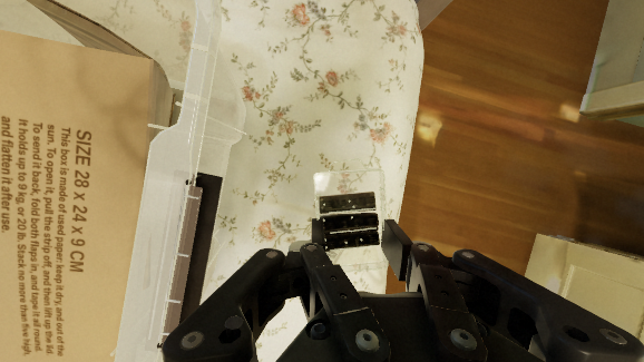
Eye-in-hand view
Compute the depth of the surface at (301, 37) in camera coordinates. (Unit: mm)
Answer: 392
How far from the camera would you say the surface at (562, 306) is? (Unit: mm)
Answer: 87
Is the surface at (382, 139) further back in the scene than the surface at (9, 173)? Answer yes or no.
Answer: Yes
Depth estimate for the surface at (254, 258), please. (Unit: mm)
Answer: 110
quick check: the surface at (641, 56) or the surface at (253, 351) closer to cam?
Answer: surface at (253, 351)
